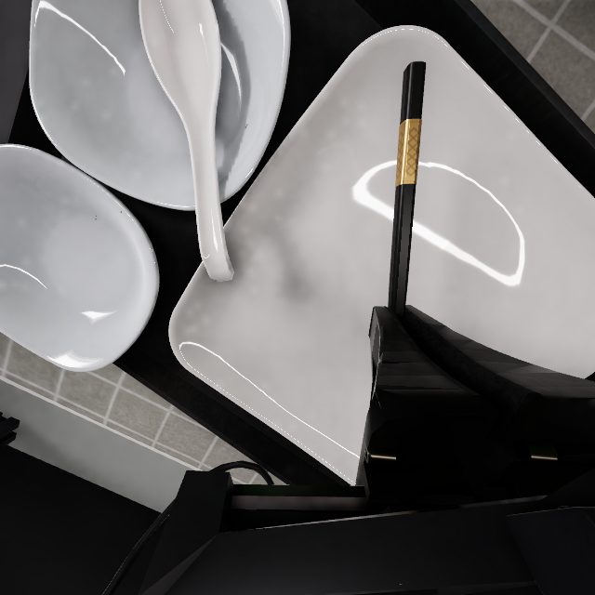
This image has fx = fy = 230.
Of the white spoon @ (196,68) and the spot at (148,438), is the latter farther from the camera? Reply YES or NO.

YES

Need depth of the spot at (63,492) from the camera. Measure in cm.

roughly 29.9 cm

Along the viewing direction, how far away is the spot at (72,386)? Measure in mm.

roughly 205 mm

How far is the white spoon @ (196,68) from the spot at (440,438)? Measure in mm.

roughly 198 mm

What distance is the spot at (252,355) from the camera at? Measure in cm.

roughly 17.4 cm

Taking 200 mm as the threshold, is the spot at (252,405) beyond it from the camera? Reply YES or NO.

NO

